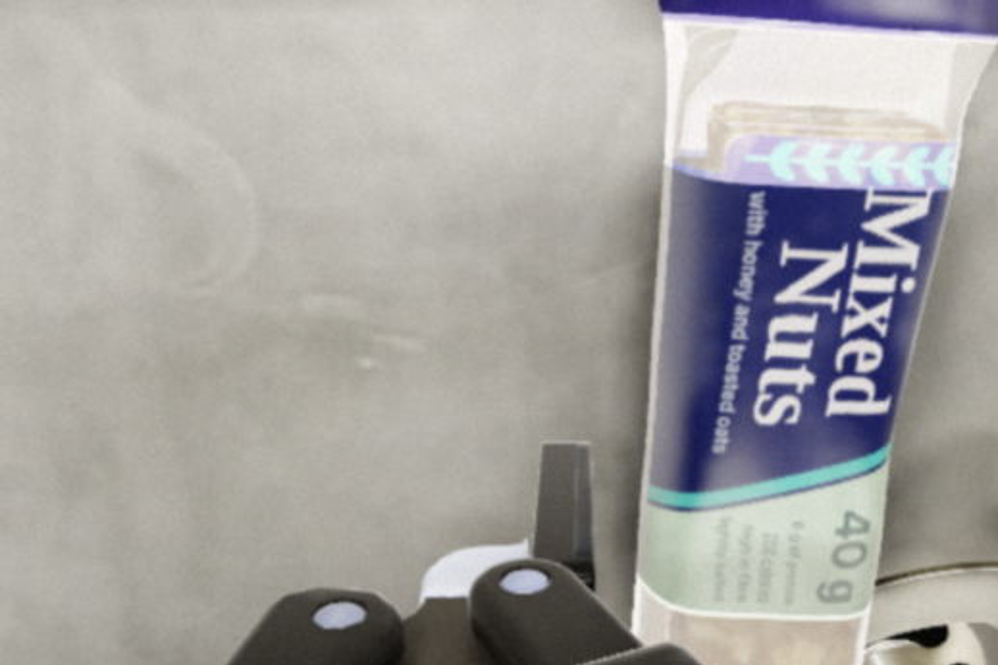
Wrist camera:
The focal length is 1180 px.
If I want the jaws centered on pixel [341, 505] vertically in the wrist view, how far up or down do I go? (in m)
down by 0.005
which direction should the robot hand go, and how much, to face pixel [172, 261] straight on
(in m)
left by 0.087 / up by 0.033
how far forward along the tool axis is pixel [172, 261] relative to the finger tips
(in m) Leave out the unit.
0.005
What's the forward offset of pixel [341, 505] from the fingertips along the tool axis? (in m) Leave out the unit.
0.006
